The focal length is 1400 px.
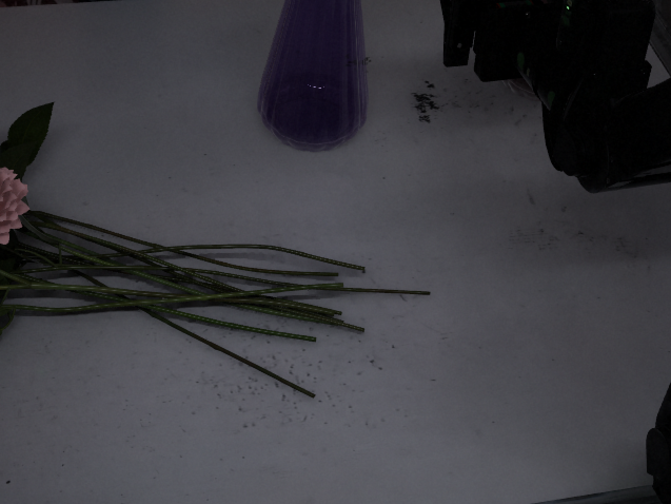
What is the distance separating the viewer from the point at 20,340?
45.00 inches

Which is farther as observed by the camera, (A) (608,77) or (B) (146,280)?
(B) (146,280)

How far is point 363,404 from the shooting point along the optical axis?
1128 millimetres

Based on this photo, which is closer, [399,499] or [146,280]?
[399,499]

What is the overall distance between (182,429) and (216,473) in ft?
0.16

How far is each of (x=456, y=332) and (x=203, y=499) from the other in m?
0.27

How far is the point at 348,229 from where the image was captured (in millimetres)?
1272

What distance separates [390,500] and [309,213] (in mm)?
319

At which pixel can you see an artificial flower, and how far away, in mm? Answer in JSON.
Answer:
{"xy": [0, 260], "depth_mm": 1154}

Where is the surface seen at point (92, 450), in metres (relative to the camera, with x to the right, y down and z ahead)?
(-0.185, 0.151, 1.071)

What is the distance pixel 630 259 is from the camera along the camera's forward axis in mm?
1279

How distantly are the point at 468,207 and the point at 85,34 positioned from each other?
44.2 cm

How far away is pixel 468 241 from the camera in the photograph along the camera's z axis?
50.21 inches

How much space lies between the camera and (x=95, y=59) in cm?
141.4

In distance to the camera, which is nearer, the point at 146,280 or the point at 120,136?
the point at 146,280

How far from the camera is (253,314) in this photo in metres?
1.19

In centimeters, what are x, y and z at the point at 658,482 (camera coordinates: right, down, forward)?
(22.5, 16.0, 97.2)

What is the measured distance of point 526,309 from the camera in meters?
1.22
